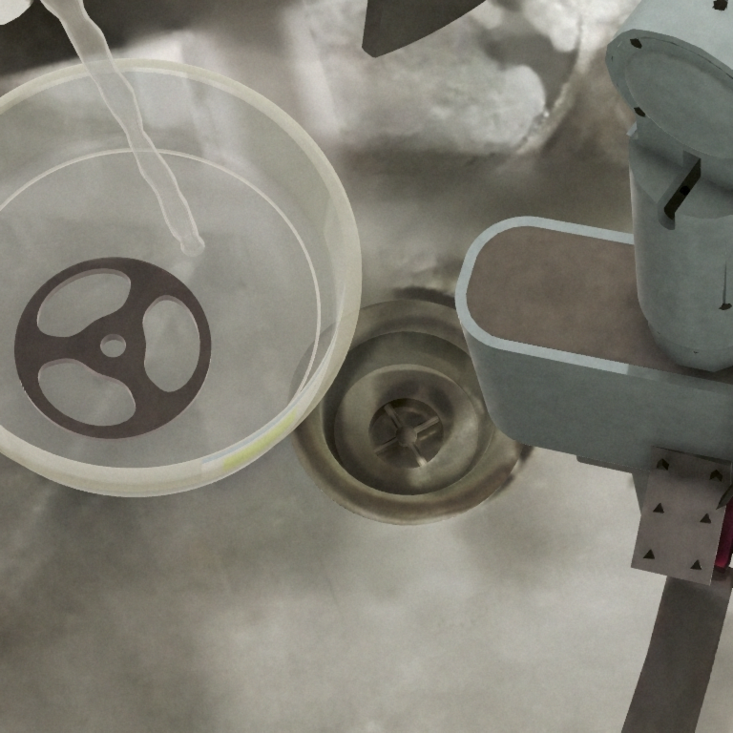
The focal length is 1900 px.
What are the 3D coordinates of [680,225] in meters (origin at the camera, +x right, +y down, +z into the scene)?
(0.082, -0.037, 0.498)

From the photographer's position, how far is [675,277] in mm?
526

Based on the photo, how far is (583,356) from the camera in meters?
0.59

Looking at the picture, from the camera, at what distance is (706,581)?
0.64m

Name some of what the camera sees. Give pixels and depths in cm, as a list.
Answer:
- dark wheel plate (45, 346): 95.1 cm

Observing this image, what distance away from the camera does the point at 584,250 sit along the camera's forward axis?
1.986ft

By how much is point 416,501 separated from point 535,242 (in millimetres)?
355

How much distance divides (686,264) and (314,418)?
465 millimetres

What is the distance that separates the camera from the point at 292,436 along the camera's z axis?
0.96 meters

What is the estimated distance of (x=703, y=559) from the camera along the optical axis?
2.094 feet

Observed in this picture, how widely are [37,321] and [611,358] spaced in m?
0.44

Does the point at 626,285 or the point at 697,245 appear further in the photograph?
the point at 626,285

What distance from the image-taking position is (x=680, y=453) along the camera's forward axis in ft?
2.06

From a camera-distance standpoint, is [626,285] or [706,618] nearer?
[626,285]

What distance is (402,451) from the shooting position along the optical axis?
1003 millimetres

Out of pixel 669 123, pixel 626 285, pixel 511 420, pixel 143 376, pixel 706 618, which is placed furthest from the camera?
pixel 143 376

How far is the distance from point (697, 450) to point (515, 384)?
0.212 feet

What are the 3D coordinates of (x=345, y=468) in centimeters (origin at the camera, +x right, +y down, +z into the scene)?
(-1.1, 5.3, 98.3)
